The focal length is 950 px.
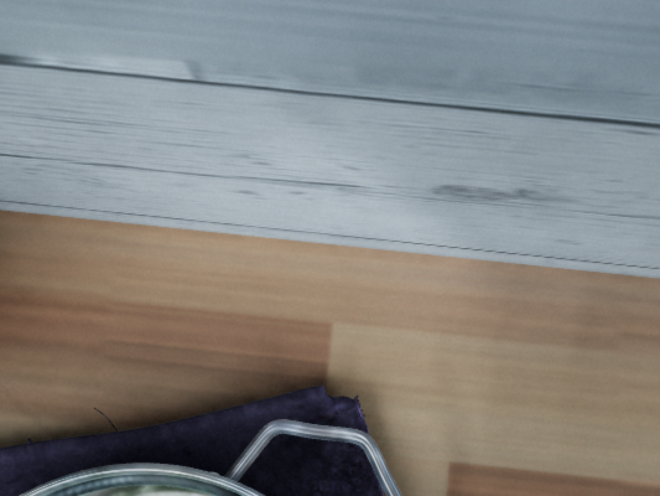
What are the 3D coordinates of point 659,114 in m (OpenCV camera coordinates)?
(0.036, -0.015, 0.105)

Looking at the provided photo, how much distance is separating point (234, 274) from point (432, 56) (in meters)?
0.140

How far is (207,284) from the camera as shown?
22.9 centimetres

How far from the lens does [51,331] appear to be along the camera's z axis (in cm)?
22.9

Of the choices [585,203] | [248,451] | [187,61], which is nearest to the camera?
[187,61]

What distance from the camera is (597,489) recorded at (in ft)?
0.712

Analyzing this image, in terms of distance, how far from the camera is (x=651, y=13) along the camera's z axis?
79mm

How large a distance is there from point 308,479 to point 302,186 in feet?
0.245

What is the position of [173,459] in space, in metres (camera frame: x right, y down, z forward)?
(-0.035, 0.047, 0.212)

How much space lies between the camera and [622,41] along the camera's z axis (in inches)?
3.37

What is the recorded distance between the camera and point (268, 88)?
112mm

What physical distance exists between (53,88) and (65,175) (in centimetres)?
6.0

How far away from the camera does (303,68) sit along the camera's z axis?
10.3 centimetres

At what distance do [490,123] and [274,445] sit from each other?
0.117 meters

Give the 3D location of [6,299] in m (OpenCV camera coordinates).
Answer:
(-0.078, 0.012, 0.230)

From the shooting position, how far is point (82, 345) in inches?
8.97

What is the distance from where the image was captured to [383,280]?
0.227 m

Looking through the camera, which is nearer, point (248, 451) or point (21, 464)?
point (248, 451)

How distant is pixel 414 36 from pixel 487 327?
0.466 ft

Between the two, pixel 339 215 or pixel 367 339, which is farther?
pixel 367 339

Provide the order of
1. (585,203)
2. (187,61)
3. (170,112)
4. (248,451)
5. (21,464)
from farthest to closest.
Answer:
(21,464) > (248,451) > (585,203) > (170,112) > (187,61)

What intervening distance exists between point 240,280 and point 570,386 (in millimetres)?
81

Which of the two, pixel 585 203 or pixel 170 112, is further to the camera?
pixel 585 203
